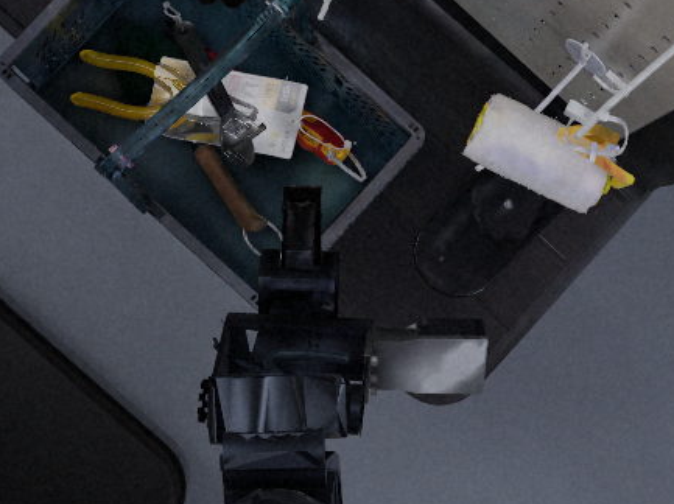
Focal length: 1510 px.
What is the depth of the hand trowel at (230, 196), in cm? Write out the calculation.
Physical size ≈ 10.4 cm
Edge pixels: (186, 141), (257, 229)
Size in the image = sqrt((257 - 186)^2 + (229 - 141)^2) = 113 px
Depth = focal length * physical size / size in the image = 1510 * 10.4 / 113 = 139.0 cm
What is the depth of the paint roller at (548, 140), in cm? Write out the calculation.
Physical size ≈ 9.4 cm
Edge pixels: (481, 110), (634, 180)
Size in the image = sqrt((634 - 481)^2 + (180 - 110)^2) = 168 px
Depth = focal length * physical size / size in the image = 1510 * 9.4 / 168 = 84.5 cm
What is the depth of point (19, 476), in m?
1.839
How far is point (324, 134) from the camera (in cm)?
133.4
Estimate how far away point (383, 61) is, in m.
1.377
